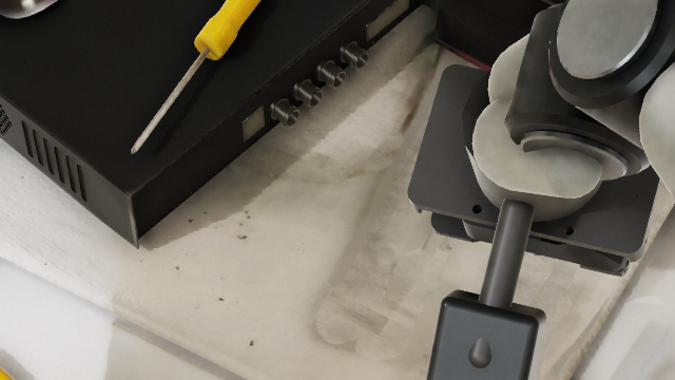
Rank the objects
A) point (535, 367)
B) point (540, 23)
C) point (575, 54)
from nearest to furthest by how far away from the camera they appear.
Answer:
point (575, 54) → point (540, 23) → point (535, 367)

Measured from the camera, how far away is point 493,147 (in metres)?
1.054

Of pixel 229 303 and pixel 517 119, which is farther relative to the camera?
pixel 229 303

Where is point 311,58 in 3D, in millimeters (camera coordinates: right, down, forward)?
(-12, -63, 1278)

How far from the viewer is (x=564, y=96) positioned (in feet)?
3.153

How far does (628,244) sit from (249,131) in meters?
0.235

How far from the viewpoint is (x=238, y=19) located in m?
1.261

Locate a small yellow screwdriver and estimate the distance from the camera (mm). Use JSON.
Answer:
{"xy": [230, 16], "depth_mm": 1258}

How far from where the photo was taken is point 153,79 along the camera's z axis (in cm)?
125.4

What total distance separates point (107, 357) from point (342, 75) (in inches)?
7.21

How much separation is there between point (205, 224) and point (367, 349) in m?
0.105

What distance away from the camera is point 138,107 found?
1244mm

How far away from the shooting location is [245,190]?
1.268m

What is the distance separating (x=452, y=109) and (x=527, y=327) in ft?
0.358

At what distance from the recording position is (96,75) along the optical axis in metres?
1.257

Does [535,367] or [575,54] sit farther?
[535,367]

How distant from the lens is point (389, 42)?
131.7 cm

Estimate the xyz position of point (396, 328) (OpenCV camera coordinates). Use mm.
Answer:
(27, 63, 1217)
